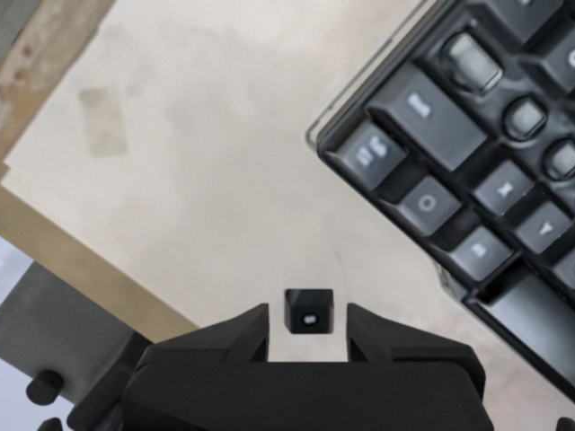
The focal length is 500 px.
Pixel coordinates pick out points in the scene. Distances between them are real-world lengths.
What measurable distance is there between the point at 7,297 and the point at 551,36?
72.9 centimetres

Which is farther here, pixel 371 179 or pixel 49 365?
pixel 49 365

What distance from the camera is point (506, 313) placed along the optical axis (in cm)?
16.5

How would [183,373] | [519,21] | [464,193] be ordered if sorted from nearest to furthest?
[183,373] < [519,21] < [464,193]

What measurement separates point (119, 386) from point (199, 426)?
1.848 ft

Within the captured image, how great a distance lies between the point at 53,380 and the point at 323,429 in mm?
697

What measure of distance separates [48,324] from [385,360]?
2.181ft

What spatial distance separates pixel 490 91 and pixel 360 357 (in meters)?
0.10

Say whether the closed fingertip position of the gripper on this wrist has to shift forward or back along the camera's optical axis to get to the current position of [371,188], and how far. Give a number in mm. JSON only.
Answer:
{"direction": "back", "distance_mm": 30}

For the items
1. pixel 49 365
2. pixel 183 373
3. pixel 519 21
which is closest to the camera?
pixel 183 373

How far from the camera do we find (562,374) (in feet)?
0.58

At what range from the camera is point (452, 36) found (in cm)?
14.2

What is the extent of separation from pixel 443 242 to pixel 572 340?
0.06 metres

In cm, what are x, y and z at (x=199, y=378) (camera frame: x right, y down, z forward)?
(-1.8, 3.3, 10.2)

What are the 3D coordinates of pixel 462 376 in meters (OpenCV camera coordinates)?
(0.035, 0.032, 0.099)

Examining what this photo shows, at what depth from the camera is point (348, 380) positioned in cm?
10.0

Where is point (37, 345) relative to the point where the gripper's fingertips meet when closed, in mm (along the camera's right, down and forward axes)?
(-344, 136, 499)

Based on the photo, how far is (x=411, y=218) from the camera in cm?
15.5

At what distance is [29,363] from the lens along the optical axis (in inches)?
27.35

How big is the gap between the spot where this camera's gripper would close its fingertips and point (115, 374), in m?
0.48

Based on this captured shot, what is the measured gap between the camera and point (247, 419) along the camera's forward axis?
0.309ft

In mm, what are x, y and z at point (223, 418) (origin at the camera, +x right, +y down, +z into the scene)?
(-12, 38, 95)

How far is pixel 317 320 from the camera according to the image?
0.18 meters

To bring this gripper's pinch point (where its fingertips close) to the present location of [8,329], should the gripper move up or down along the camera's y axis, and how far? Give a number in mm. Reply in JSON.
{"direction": "down", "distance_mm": 114}

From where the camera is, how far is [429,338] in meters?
0.12

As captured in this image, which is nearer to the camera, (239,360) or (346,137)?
(239,360)
